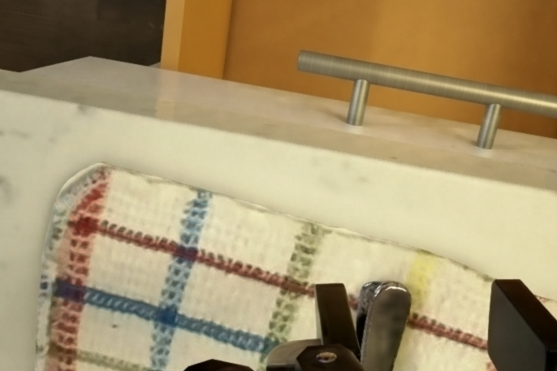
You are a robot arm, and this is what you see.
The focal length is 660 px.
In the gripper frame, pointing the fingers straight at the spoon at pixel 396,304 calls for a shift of 1cm to the right and 3cm down.
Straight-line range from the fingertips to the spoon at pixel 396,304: 8cm.
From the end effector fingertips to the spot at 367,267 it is 8cm.
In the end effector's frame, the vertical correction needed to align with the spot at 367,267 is 2cm down.
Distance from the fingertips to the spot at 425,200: 8cm.
